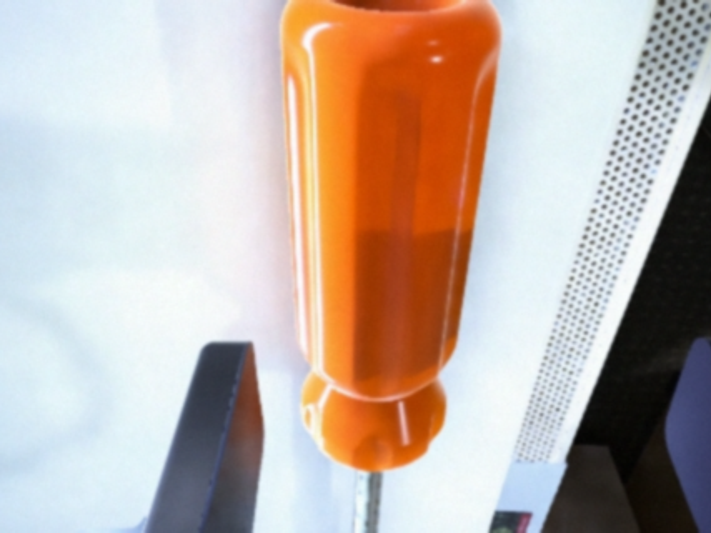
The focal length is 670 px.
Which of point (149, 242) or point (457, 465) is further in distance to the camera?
point (457, 465)

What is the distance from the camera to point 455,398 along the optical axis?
157 millimetres

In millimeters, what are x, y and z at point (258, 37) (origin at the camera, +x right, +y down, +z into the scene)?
(-16, -37, 109)

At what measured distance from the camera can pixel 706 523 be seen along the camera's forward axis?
0.087 meters

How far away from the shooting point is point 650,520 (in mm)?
1200

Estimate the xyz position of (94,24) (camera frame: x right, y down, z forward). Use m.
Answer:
(-0.042, -0.039, 0.108)

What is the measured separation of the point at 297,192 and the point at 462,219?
2.5 centimetres

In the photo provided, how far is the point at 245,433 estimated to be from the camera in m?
0.087

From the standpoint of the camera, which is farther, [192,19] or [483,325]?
[483,325]

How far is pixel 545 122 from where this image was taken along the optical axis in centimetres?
11.7

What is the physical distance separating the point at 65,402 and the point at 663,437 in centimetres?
121.5

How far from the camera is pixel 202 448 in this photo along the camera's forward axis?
0.246 feet

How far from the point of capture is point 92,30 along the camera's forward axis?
0.109 meters

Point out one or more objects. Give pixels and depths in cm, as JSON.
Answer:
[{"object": "orange screwdriver", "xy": [373, 390], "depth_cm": 11.6}]

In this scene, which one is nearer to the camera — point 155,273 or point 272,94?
point 272,94

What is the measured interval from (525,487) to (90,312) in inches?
14.49

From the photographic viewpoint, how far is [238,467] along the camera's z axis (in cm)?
8.3
